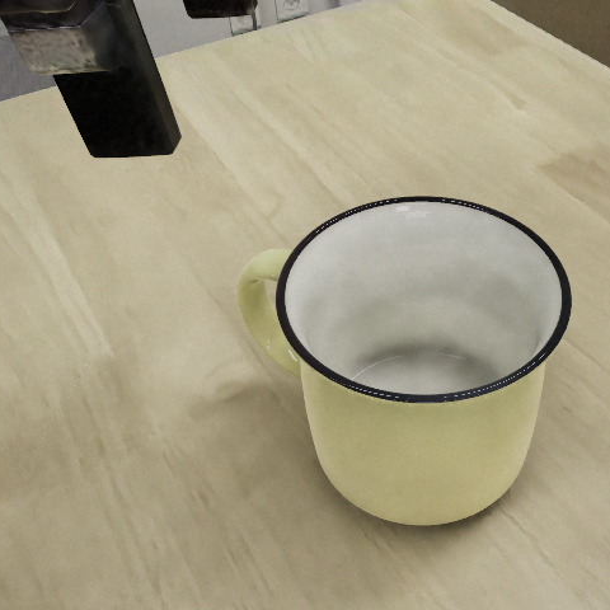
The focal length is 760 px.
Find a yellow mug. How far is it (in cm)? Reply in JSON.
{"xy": [439, 380], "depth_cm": 31.6}
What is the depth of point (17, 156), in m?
0.46
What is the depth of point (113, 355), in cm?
34.4
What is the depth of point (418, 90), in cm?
50.7
